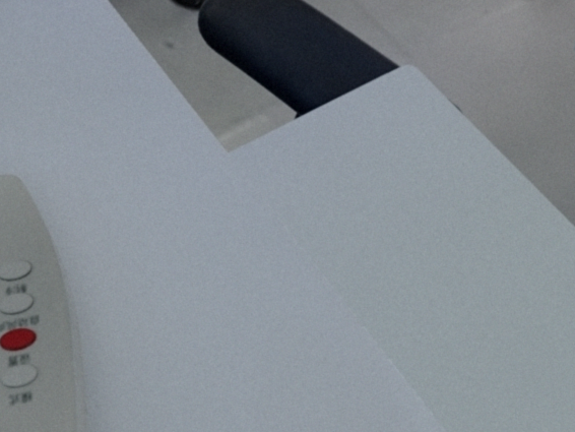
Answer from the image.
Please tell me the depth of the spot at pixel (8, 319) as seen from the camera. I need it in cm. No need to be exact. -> 19 cm
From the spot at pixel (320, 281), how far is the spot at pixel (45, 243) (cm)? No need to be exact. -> 7 cm
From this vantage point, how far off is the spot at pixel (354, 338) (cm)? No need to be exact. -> 20 cm
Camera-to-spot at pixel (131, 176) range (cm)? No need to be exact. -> 23 cm
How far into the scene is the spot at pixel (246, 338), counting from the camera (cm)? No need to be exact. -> 21 cm
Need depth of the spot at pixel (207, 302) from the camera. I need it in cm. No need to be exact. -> 21 cm
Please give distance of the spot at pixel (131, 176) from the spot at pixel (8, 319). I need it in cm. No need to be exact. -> 6 cm
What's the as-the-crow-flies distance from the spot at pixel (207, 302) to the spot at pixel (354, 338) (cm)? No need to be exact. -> 4 cm
